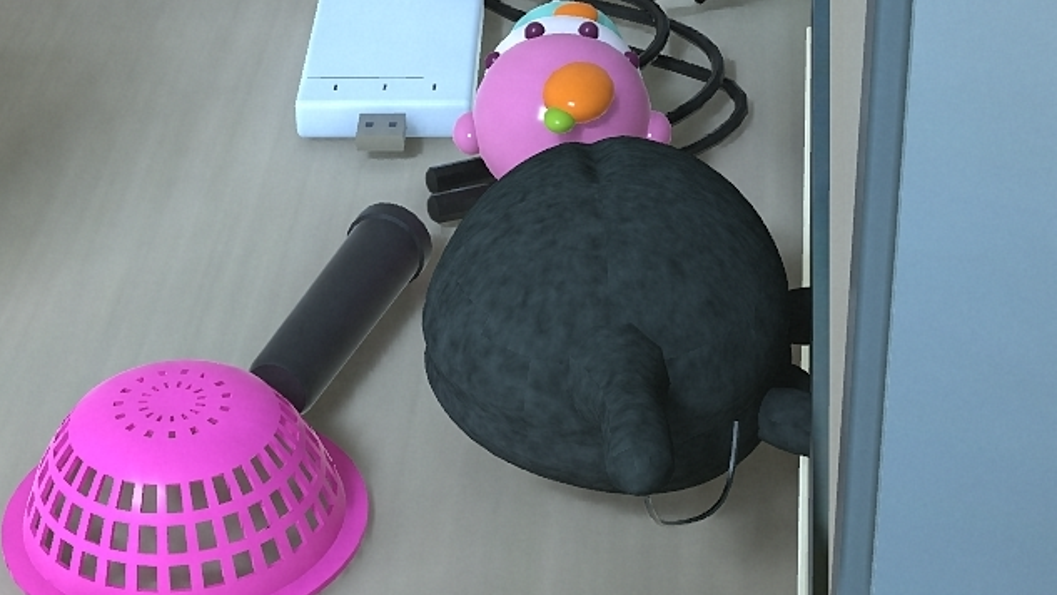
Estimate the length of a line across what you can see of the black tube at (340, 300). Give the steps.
Actual span ≈ 1.7 cm
Edge pixels: (314, 279), (373, 327)
Apparent span = √((373 - 314)² + (327 - 279)²) = 76 px
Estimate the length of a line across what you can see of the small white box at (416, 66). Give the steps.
Actual span ≈ 4.6 cm
Edge pixels: (304, 66), (478, 66)
Apparent span = 478 - 304 = 174 px
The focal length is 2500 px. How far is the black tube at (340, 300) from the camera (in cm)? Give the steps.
Depth = focal length · actual span / apparent span = 2500 · 1.7 / 76 = 55.9 cm
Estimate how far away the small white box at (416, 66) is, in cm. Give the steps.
Depth = focal length · actual span / apparent span = 2500 · 4.6 / 174 = 66.1 cm
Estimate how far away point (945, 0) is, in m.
0.27
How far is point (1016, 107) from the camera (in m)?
0.27
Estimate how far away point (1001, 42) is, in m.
0.27
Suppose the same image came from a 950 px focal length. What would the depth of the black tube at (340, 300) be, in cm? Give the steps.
Depth = focal length · actual span / apparent span = 950 · 1.7 / 76 = 21.2 cm
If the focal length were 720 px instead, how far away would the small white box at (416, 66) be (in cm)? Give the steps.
Depth = focal length · actual span / apparent span = 720 · 4.6 / 174 = 19.0 cm
